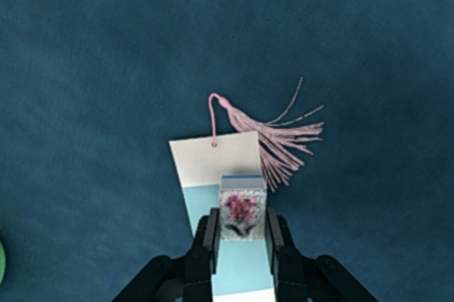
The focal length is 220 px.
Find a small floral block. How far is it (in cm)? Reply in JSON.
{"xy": [233, 192], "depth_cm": 14.5}
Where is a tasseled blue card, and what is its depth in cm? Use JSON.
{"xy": [201, 166], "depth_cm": 17.6}
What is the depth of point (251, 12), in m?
0.144
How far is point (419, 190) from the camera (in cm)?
18.7
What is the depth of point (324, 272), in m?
0.103
